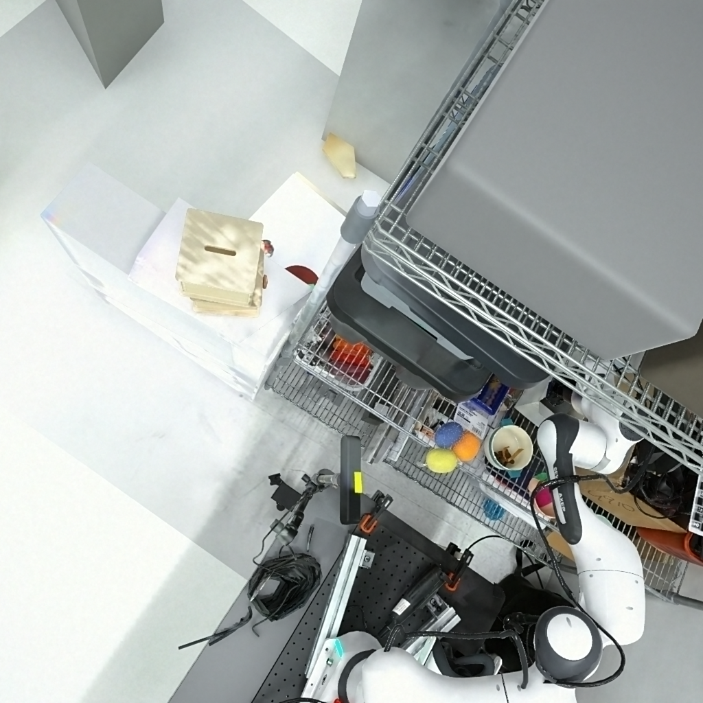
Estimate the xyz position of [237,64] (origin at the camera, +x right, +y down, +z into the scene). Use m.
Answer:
(-0.510, -1.287, 2.475)

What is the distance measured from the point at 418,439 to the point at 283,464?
79.8cm

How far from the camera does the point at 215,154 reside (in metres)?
2.363

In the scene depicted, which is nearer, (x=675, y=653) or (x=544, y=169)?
(x=544, y=169)

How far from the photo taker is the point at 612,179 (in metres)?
0.604

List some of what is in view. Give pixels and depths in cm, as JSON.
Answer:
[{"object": "wooden box", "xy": [226, 266], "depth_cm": 118.2}]

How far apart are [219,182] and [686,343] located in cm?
205.5

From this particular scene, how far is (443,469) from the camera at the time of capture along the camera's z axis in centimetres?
148.1

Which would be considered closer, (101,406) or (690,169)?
(690,169)

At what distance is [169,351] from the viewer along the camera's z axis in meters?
2.151

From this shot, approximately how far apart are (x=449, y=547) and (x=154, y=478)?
1.128 meters

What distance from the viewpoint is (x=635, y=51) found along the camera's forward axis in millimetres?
651

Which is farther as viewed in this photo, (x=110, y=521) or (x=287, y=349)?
(x=110, y=521)

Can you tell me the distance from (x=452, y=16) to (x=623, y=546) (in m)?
1.510

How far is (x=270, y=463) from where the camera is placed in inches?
84.63

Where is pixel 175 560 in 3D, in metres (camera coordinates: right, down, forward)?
(-0.640, 0.760, 2.004)

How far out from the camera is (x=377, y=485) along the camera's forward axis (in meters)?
2.226

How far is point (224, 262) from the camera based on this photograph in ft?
3.879
